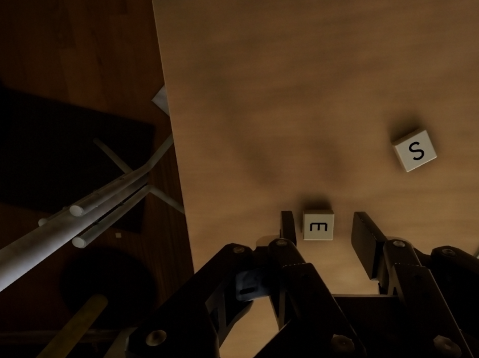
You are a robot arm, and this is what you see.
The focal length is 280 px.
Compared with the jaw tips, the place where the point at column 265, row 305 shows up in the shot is lower.
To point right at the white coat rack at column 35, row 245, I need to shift 0.319 metres left and 0.102 metres down.
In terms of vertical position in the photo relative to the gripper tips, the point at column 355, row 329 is further down.
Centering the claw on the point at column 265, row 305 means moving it 0.034 metres left and 0.071 metres down.
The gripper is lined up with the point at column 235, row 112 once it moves 0.051 metres left and 0.066 metres up.
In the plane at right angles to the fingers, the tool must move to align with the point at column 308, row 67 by 0.009 metres left and 0.090 metres up.
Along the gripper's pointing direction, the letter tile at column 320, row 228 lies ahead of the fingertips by 0.007 metres.
